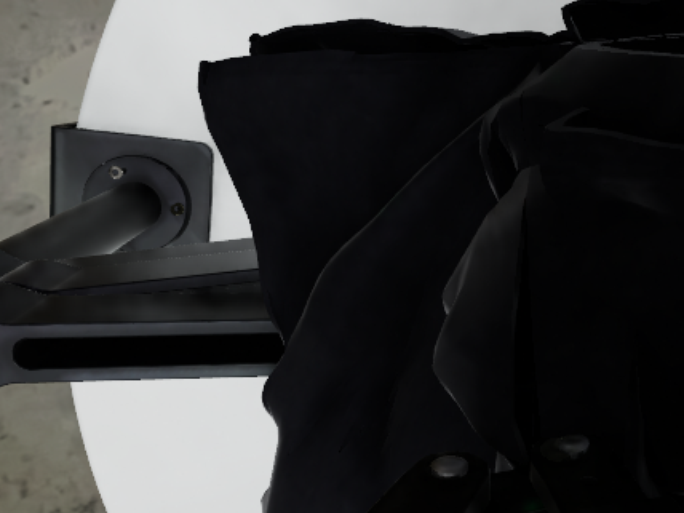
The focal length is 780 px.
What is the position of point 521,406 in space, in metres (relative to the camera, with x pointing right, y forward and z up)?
(0.035, 0.150, -0.029)

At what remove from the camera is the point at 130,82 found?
0.461 m

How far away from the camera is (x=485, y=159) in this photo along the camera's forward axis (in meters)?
0.149

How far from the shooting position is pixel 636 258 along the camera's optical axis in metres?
0.109

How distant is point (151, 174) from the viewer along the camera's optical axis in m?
0.462

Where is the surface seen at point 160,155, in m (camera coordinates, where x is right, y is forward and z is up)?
(-0.096, 0.464, 0.057)

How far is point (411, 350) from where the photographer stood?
0.685 feet

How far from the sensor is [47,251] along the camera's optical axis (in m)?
0.342

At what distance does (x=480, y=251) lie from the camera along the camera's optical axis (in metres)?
0.133

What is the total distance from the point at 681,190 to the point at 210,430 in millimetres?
449

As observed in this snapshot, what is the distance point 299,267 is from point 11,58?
1.086 meters

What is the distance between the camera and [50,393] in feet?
4.290

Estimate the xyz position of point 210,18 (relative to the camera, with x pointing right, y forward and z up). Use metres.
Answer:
(-0.069, 0.447, 0.132)

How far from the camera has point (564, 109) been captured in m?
0.124
